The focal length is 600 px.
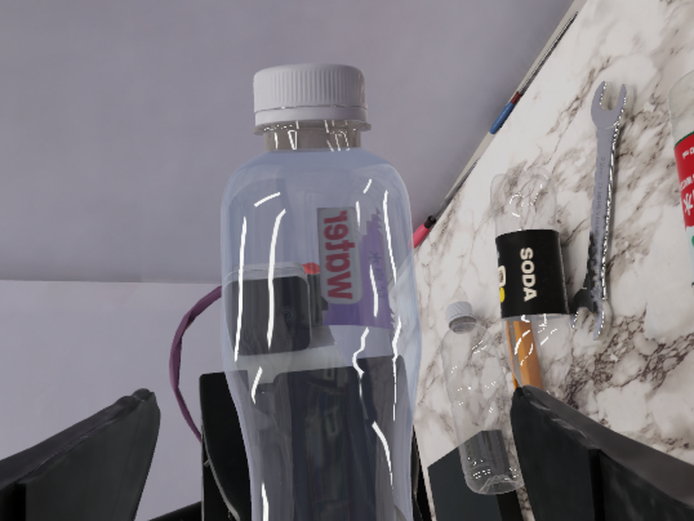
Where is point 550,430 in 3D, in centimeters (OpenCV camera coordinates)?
(4.1, 3.4, 12.0)

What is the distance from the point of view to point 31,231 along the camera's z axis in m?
0.843

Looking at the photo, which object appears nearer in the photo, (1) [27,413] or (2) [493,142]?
(2) [493,142]

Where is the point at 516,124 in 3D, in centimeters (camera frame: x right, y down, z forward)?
(18.7, -15.0, 65.5)

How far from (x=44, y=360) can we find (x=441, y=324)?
583 millimetres

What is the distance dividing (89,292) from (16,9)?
0.517 metres

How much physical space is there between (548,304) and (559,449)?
43.7cm

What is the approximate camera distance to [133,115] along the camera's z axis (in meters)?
0.666

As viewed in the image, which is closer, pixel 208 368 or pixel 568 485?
pixel 568 485

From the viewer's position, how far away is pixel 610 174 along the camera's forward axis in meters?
0.500

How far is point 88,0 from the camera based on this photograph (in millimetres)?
538

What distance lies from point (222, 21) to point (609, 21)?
1.160ft

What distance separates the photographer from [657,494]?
0.082m

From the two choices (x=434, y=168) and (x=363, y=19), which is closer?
(x=363, y=19)

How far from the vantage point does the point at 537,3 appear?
1.915 feet

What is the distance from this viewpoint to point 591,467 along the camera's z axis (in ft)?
0.332

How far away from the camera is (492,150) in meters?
0.704
